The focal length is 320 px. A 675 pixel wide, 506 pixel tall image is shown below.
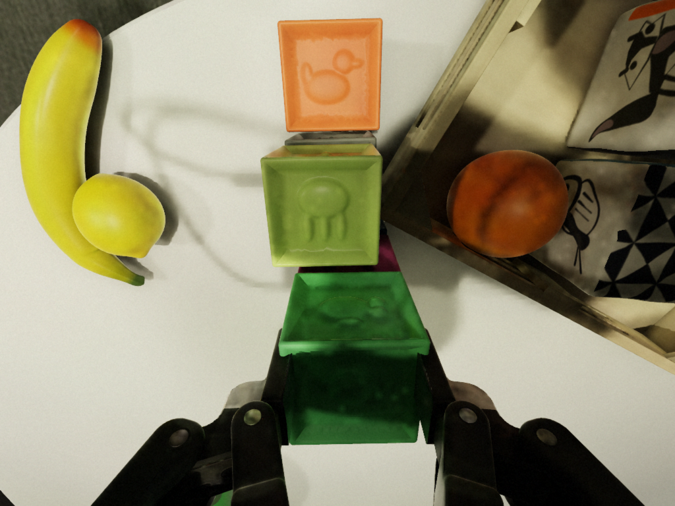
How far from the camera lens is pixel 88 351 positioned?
326 millimetres

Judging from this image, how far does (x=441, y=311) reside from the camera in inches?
11.84

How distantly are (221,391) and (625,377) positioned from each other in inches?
16.57

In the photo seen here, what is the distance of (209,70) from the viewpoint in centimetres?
22.1

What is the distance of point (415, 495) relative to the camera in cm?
42.0

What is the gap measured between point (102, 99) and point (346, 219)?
0.208 m

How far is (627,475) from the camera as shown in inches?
15.64

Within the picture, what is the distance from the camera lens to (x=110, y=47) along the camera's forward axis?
0.216 metres

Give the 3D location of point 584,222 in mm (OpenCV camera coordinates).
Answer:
(154, -19, 201)

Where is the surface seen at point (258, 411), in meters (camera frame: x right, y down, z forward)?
(-0.022, 0.045, 0.091)

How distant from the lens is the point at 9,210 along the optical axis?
0.265 metres

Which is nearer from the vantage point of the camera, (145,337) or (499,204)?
(499,204)

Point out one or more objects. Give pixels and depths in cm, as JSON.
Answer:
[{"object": "yellow lemon", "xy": [114, 229], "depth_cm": 21.5}, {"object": "orange block", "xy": [318, 76], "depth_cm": 17.7}, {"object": "orange fruit", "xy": [519, 201], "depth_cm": 18.2}, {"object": "lime green block", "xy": [314, 210], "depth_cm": 15.2}, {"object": "yellow banana", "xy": [78, 67], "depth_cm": 20.0}, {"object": "gray block", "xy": [296, 138], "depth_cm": 21.1}]

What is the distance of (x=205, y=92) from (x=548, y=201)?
232mm

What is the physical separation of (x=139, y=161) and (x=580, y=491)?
297 millimetres

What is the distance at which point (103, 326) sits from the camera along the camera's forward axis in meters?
0.313

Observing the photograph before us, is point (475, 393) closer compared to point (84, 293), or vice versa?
point (475, 393)

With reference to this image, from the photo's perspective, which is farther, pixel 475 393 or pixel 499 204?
pixel 499 204
